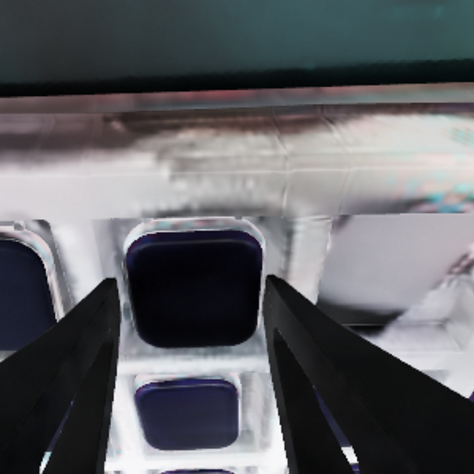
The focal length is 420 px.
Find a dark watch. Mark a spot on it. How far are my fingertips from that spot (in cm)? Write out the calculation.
Where the fingertips would meet: pixel (191, 292), depth ≈ 11.9 cm
Dark watch: pixel (201, 278), depth ≈ 11.0 cm
Forward = object depth - fingertip depth = 11.0 - 11.9 = -0.9 cm
Right of the fingertips ≈ 0.2 cm
Down from the fingertips ≈ -0.5 cm
Distance = sqrt(forward^2 + right^2 + down^2) = sqrt((-0.9)^2 + 0.2^2 + (-0.5)^2) = 1.0 cm
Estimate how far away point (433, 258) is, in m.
0.115
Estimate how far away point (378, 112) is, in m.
0.103
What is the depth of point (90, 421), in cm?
9.7
